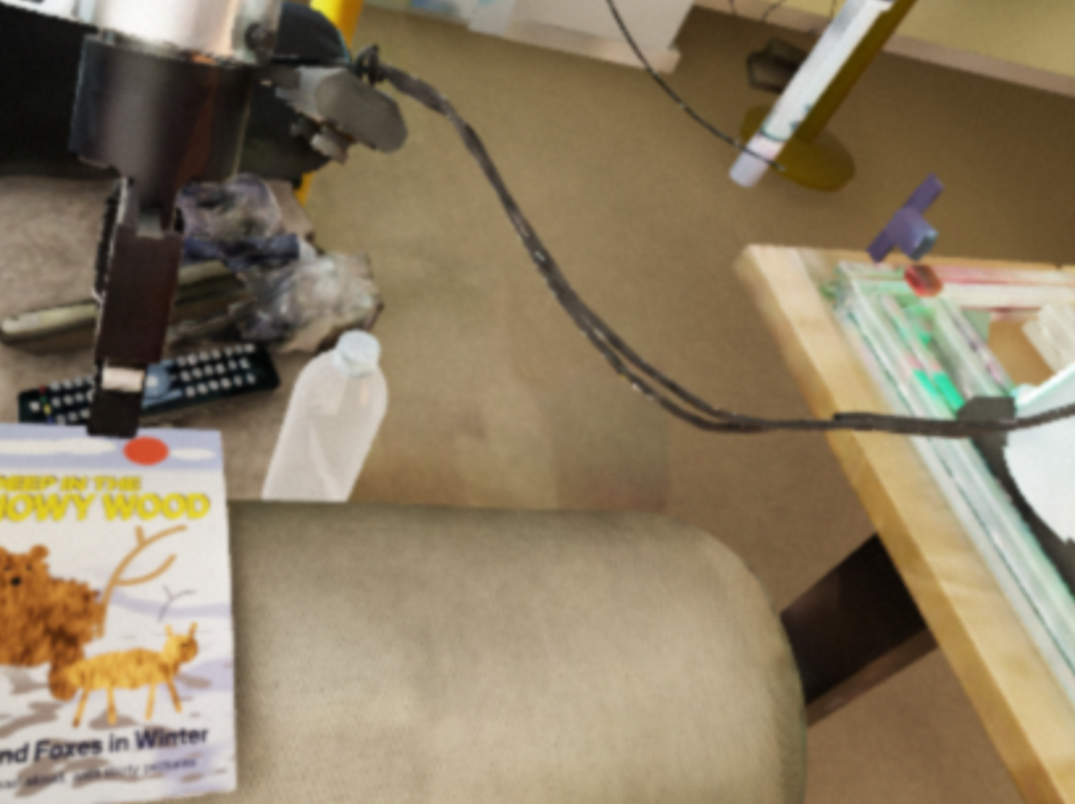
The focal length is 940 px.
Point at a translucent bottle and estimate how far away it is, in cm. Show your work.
Position in the image: (335, 413)
Edges: (284, 419), (370, 448)
Size in the image = √((370 − 284)² + (448 − 419)²) = 91 px
Physical size ≈ 6.2 cm
Distance from the camera = focal length × physical size / size in the image = 940 × 6.2 / 91 = 64.0 cm
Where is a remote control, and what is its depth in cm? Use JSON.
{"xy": [214, 374], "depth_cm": 75.9}
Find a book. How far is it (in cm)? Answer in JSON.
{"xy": [101, 545], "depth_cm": 50.8}
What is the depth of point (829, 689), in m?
0.799
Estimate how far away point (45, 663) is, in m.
0.454
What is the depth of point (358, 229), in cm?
192.3
